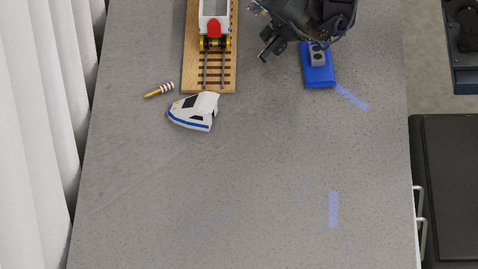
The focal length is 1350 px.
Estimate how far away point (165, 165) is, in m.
2.533
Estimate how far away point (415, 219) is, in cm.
249.1
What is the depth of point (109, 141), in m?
2.574
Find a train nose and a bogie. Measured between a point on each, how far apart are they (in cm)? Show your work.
Train nose: at (192, 106), depth: about 257.1 cm
Bogie: at (205, 41), depth: about 271.0 cm
Gap across the image: about 13.7 cm
Depth gap = 271.0 - 257.1 = 13.9 cm
Total distance = sqrt(gap across the image^2 + depth gap^2) = sqrt(13.7^2 + 13.9^2) = 19.5 cm
